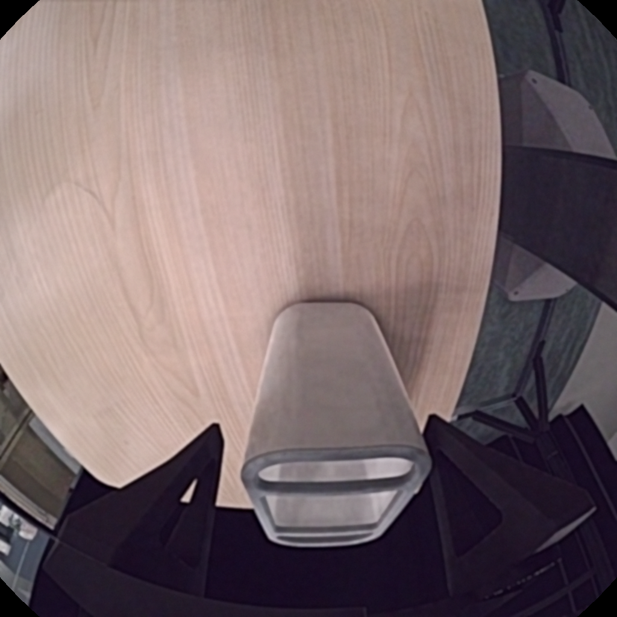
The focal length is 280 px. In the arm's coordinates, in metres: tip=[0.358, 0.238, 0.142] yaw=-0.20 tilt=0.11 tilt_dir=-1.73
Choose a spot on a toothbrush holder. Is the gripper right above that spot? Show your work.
Toothbrush holder: at (337, 350)
Where the gripper would land: (318, 319)
Gap right in the picture ~ 0.007 m
Gap up in the picture ~ 0.016 m (measured in the arm's xy plane; from this camera angle, the point appears below the landing spot)
Picture right, in the arm's axes = (cos(yaw), sin(yaw)) = (cos(-0.20), sin(-0.20)) = (0.980, -0.199)
Picture up, in the arm's axes = (-sin(yaw), cos(yaw)) = (0.199, 0.980)
Move = gap right * picture right + gap up * picture up = 0.007 * (0.980, -0.199) + 0.016 * (0.199, 0.980) = (0.010, 0.014) m
New position = tip + move = (0.358, 0.238) + (0.010, 0.014) = (0.368, 0.252) m
Distance to move = sqrt(0.010**2 + 0.014**2) = 0.017 m
Lined up (within 0.02 m)? 0.017 < 0.02, so yes
